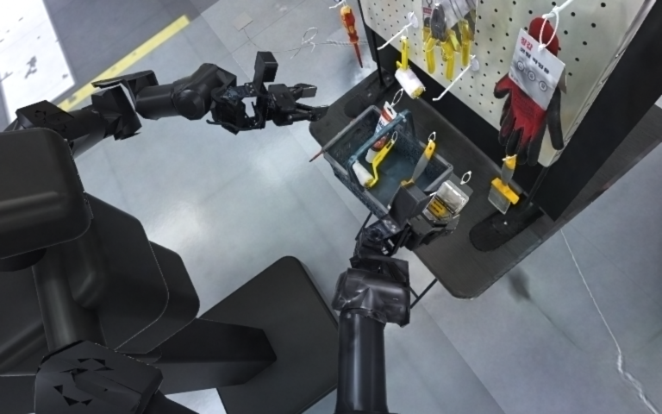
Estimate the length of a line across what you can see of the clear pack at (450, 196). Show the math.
Actual size: about 6.2 cm
Edge pixels: (439, 187), (463, 206)
Size in pixels = sqrt((463 - 439)^2 + (206 - 187)^2) = 31 px
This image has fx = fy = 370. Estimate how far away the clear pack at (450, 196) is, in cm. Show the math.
Distance from the camera = focal length * actual size / size in pixels = 370 * 6.2 / 31 = 74.0 cm
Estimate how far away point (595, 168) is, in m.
0.674
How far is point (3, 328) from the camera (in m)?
0.500
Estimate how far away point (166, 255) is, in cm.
75.5
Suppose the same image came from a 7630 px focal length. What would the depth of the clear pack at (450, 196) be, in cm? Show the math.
Distance from the camera = focal length * actual size / size in pixels = 7630 * 6.2 / 31 = 1526.0 cm
